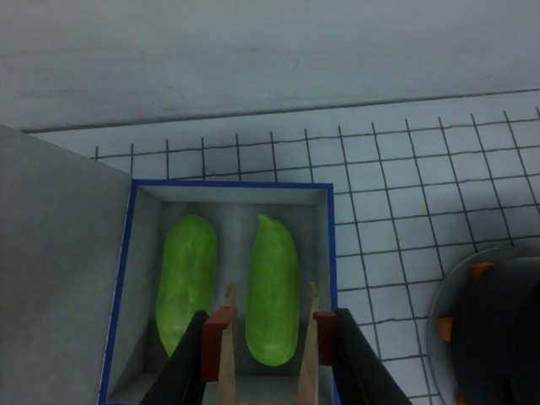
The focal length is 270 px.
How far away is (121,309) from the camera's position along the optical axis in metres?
0.210

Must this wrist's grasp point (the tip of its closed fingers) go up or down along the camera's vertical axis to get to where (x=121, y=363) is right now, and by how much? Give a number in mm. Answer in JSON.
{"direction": "down", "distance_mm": 75}

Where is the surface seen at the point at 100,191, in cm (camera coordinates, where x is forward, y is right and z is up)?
(20.5, -13.1, 0.8)

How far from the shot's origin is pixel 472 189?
1.143 feet

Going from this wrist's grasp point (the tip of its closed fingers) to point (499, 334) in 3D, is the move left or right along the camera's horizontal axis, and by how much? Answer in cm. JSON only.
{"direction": "right", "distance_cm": 19.8}

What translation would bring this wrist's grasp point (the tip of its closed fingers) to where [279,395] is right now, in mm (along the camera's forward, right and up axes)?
(92, 5, -99)

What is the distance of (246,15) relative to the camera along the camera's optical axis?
0.243 m

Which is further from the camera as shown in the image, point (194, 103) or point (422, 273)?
point (194, 103)

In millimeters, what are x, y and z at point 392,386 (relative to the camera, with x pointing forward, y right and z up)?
(82, 38, -57)

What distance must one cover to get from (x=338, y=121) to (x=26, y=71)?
0.369 meters

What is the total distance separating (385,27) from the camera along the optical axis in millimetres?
267

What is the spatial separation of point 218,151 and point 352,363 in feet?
1.026

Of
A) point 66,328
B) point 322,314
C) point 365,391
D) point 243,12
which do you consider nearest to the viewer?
point 365,391

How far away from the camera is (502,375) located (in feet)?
0.724

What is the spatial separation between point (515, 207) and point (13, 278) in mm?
505

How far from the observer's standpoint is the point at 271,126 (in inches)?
14.56

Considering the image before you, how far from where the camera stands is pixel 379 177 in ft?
1.155

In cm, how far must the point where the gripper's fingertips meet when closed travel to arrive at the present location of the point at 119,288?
15.4

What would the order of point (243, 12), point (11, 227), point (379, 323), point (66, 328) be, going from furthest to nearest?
point (379, 323) → point (243, 12) → point (66, 328) → point (11, 227)

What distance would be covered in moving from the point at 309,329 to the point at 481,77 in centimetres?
43.3

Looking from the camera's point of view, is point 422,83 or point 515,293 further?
point 422,83

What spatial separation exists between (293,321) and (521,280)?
217mm

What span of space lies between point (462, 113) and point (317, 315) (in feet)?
1.337

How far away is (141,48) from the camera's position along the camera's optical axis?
0.268 meters

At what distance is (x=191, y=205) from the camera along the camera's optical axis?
0.932 feet

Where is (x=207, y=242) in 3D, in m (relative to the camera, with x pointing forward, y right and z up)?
(0.242, -0.057, -0.037)

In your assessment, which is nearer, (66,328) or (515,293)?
(66,328)
